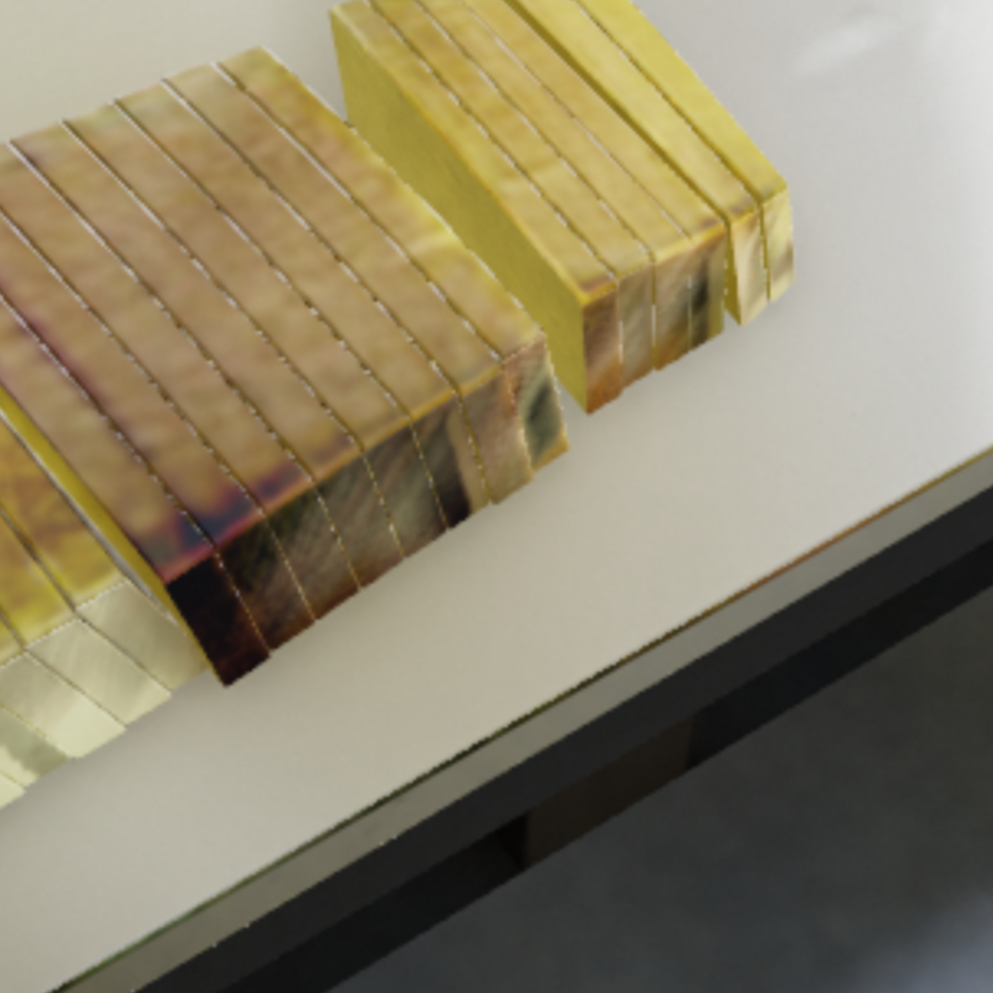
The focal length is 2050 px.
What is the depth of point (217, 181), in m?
0.421
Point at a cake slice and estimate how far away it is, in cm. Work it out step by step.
Location: (158, 116)
Opposite edges: (153, 82), (487, 504)
Apparent size = sqrt((487 - 153)**2 + (504 - 82)**2) = 538 px
True size ~ 11.6 cm
Depth = focal length * true size / apparent size = 2050 * 11.6 / 538 = 44.2 cm
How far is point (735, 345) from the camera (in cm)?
47.0
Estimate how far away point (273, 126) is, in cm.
43.3
